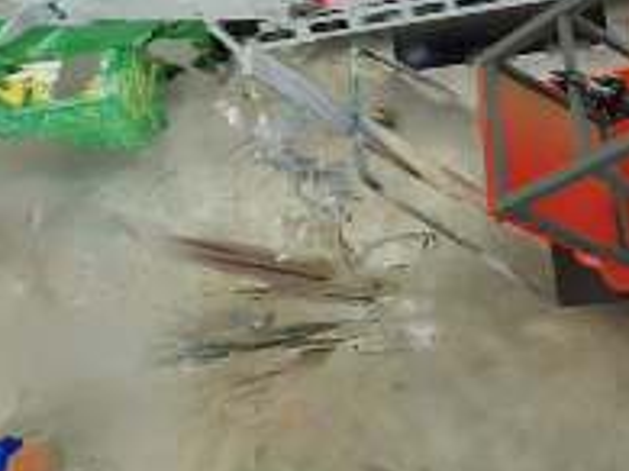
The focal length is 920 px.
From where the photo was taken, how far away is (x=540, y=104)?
183.4cm

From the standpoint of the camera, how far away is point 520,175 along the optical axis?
5.584 feet

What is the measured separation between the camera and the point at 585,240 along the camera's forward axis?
172.3 centimetres

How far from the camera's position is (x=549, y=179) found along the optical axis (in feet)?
5.008

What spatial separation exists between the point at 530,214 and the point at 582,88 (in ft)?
0.811

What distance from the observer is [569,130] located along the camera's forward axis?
1.866 m

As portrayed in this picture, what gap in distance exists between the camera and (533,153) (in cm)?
175.6

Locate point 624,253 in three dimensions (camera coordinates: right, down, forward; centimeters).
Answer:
(62.5, 3.3, 178.9)

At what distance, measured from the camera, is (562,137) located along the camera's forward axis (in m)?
1.841

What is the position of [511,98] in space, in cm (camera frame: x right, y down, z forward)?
(40.5, -27.0, 177.7)

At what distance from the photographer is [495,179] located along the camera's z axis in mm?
1643
